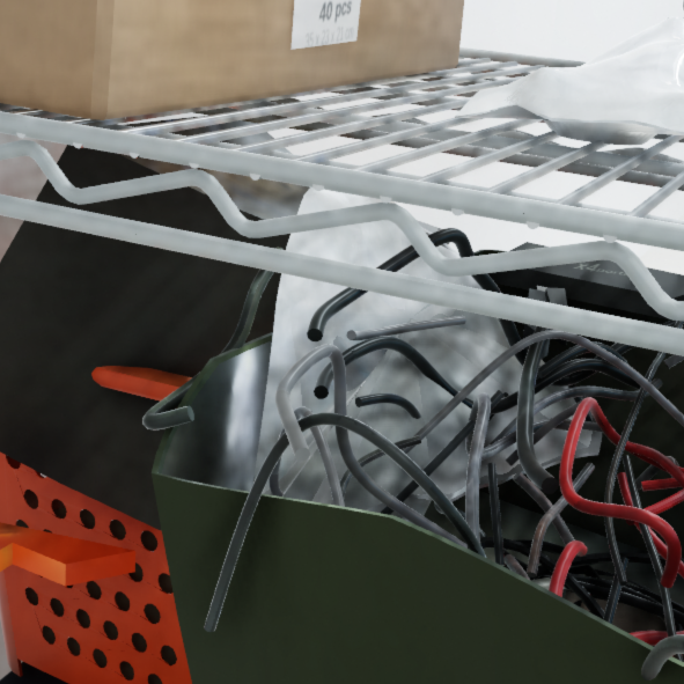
Camera distance of the white plastic bag at (615, 94)?
1. 192.6 centimetres
2. 20.2 centimetres
3. 90.8 centimetres
4. 42.8 centimetres
Answer: 4
Is the distance from the camera to pixel (130, 677) smaller than the distance from the camera to pixel (155, 475)?
1. Yes
2. No
Answer: 2
From the camera, how far is pixel (160, 237)?
1. 73.3 centimetres
2. 34.4 centimetres
Answer: 2
Along the viewing direction, how far away is pixel (365, 86)?
1. 88.4 centimetres
2. 58.8 centimetres
Answer: 2
Does pixel (323, 532) or pixel (613, 476) sit farther from the camera?
1. pixel (323, 532)
2. pixel (613, 476)
Answer: 2
How far away does pixel (429, 347) sit from the point where this was shot?
1. 49.0 centimetres
2. 28.9 centimetres
3. 82.9 centimetres
Answer: 1
